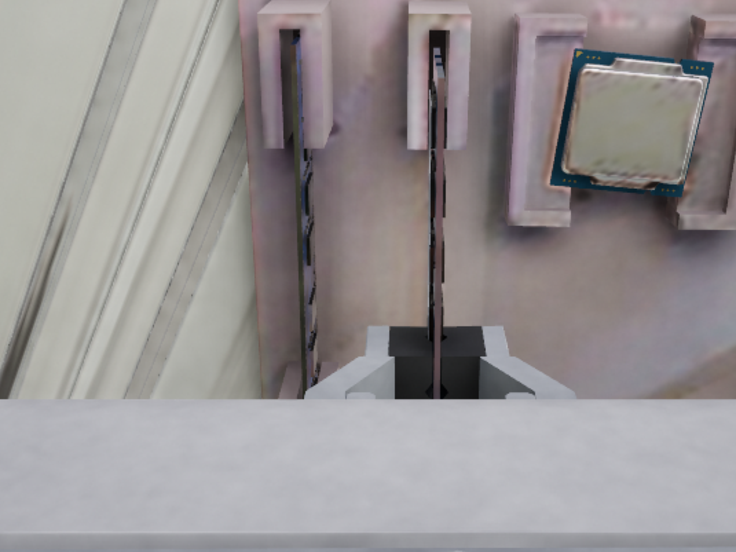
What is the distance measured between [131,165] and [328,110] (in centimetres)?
6.7

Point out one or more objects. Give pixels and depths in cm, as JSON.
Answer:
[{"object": "silver processor chip", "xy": [611, 149], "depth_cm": 24.8}, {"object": "dark memory module", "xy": [435, 325], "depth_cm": 19.7}]

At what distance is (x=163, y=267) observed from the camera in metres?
0.292

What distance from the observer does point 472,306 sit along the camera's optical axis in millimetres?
284

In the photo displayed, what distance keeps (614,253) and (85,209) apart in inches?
6.20

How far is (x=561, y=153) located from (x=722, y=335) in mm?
83

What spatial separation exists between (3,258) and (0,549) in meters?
0.172

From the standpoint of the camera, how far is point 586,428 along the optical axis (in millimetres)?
157

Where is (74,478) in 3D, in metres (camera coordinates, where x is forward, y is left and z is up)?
(0.148, 0.045, -0.031)

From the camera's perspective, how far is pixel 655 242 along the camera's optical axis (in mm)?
273

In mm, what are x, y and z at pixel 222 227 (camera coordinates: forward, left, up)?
(286, 44, 14)

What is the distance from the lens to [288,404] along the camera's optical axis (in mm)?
167

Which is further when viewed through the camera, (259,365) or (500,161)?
(259,365)

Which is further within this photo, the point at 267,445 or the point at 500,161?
the point at 500,161

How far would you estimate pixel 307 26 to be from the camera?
23.0 centimetres

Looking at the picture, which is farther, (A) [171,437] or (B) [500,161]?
(B) [500,161]

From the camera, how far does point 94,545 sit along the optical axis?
0.137 metres

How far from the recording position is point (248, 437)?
0.157 metres
